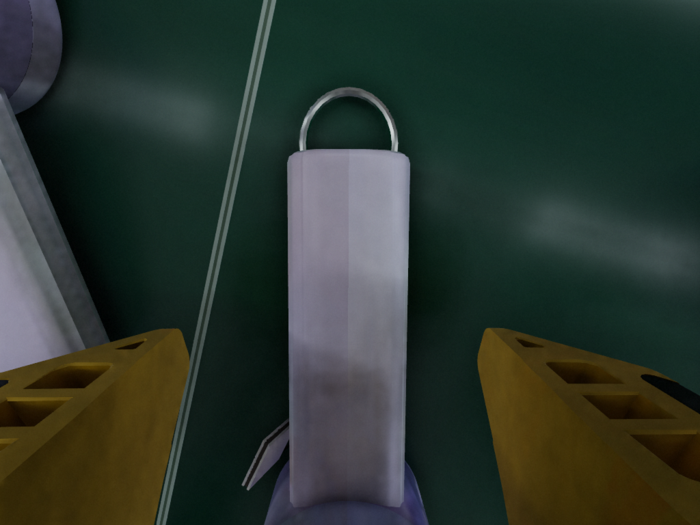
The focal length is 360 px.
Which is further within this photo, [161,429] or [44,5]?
[44,5]

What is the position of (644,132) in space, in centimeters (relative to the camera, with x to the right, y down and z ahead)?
(10.6, -4.7, 13.2)

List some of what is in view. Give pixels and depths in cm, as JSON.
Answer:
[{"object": "lavender handheld fan", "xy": [361, 230], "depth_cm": 10.9}]

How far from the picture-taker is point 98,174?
0.133m

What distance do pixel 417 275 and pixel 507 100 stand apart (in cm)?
7.0

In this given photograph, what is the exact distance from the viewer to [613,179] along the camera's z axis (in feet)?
0.443

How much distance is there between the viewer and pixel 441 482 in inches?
6.37

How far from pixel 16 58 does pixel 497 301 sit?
17.7 centimetres

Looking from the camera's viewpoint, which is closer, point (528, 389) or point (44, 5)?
point (528, 389)

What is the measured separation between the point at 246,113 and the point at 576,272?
0.138 metres

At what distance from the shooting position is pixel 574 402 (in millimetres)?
62

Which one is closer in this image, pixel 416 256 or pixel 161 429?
pixel 161 429

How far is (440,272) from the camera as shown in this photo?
0.142m

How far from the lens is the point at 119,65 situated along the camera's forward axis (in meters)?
0.125

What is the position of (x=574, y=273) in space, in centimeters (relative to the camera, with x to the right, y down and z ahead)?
(8.8, 0.4, 14.2)

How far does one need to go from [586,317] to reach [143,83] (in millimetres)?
188

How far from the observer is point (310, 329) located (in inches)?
4.42

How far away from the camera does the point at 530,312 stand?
14.6 centimetres
